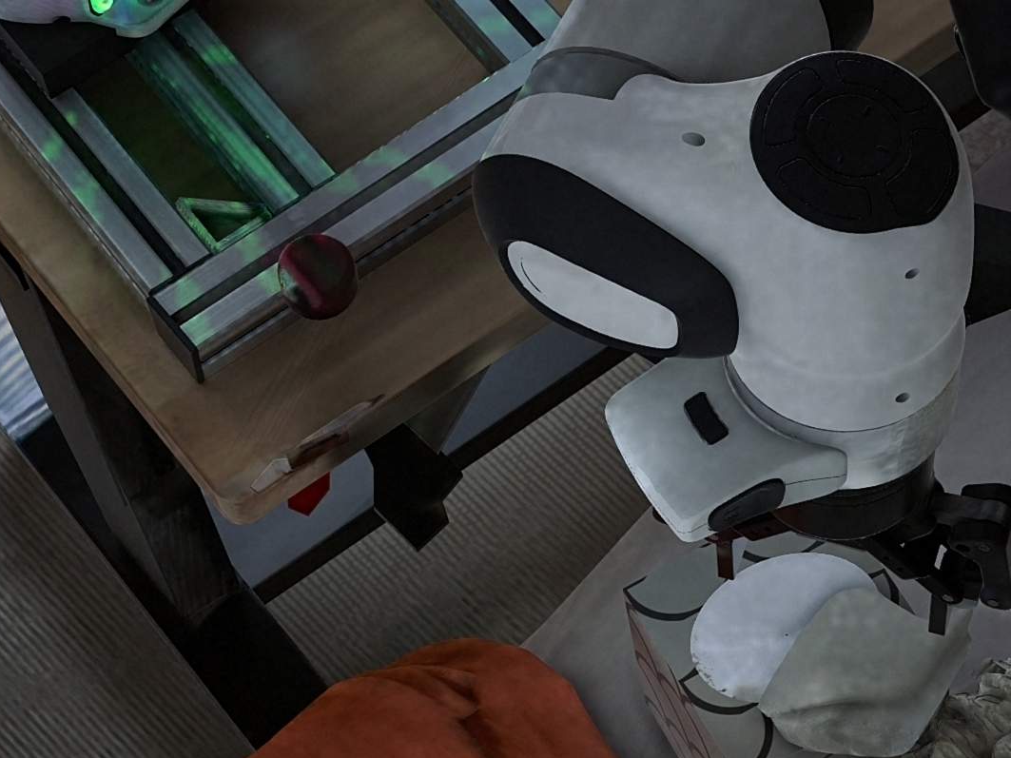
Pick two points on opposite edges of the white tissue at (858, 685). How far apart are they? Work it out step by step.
True size ≈ 7.6 cm
Edge pixels: (824, 752), (900, 607)
Size in the image = √((900 − 824)² + (752 − 607)²) = 164 px
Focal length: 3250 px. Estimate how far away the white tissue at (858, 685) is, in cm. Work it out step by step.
Depth = focal length × true size ÷ size in the image = 3250 × 7.6 ÷ 164 = 150.6 cm
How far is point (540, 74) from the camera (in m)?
1.16
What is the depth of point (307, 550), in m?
2.31
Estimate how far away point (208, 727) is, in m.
2.39
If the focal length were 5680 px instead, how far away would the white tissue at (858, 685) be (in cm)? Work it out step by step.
Depth = focal length × true size ÷ size in the image = 5680 × 7.6 ÷ 164 = 263.2 cm
